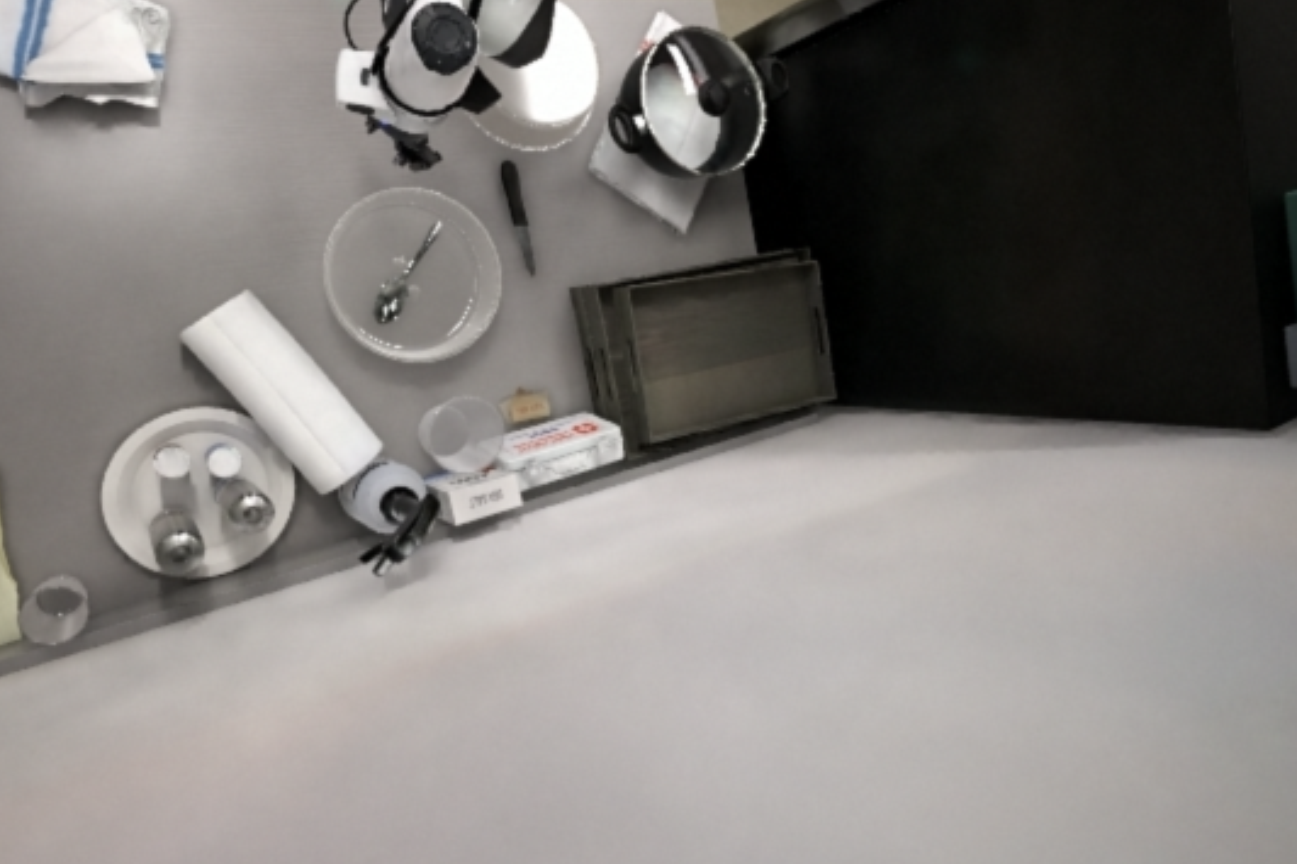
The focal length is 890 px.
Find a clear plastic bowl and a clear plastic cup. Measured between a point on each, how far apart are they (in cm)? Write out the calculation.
Clear plastic bowl: at (439, 322), depth ≈ 137.6 cm
Clear plastic cup: at (473, 427), depth ≈ 138.9 cm
Gap across the image ≈ 16.9 cm
Depth gap = 138.9 - 137.6 = 1.3 cm
Total distance = sqrt(gap across the image^2 + depth gap^2) = sqrt(16.9^2 + 1.3^2) = 16.9 cm
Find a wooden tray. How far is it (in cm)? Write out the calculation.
Pixel: (738, 322)
Opposite edges: (715, 275), (736, 423)
Apparent span = sqrt((736 - 715)^2 + (423 - 275)^2) = 149 px
Real span ≈ 26.1 cm
Depth = focal length * real span / apparent span = 890 * 26.1 / 149 = 155.9 cm
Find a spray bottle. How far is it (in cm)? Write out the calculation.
Pixel: (354, 490)
Opposite edges: (357, 520), (404, 465)
Apparent span = sqrt((404 - 357)^2 + (520 - 465)^2) = 72 px
Real span ≈ 9.4 cm
Depth = focal length * real span / apparent span = 890 * 9.4 / 72 = 116.2 cm
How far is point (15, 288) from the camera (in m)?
1.104
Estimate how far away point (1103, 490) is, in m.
0.968
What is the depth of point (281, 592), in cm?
116.2
